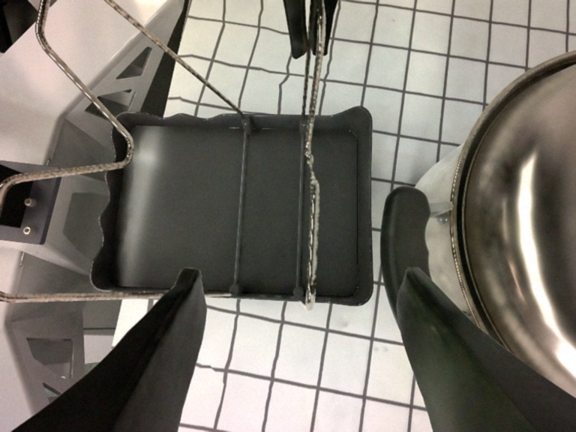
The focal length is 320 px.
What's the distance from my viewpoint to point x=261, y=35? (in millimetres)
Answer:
Around 334 mm.
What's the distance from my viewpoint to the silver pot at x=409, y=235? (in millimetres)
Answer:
Around 142 mm.
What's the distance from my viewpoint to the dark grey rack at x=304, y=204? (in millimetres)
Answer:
Around 255 mm.
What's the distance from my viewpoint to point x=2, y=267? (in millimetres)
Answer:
Around 326 mm.
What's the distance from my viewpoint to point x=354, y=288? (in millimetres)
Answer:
Around 242 mm.
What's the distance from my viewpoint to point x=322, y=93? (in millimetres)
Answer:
Around 322 mm.
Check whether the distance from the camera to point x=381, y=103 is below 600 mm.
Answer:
yes
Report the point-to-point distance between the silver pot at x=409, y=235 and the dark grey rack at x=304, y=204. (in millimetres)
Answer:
That's roughly 121 mm.
